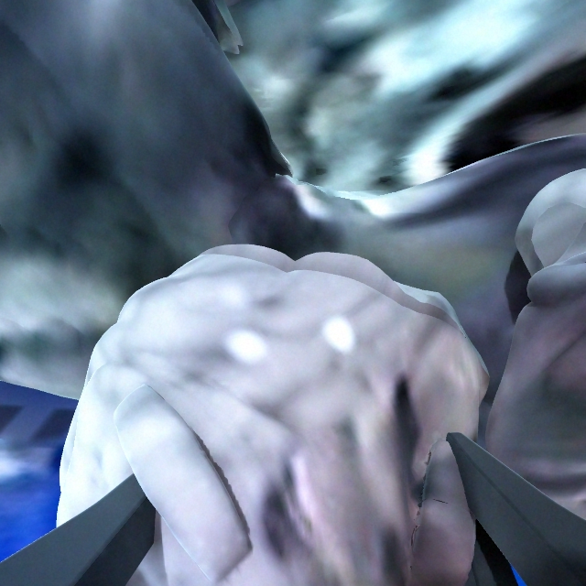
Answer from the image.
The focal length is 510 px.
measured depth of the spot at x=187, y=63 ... 5 in
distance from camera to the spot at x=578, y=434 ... 4 in
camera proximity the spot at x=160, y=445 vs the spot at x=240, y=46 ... the spot at x=160, y=445
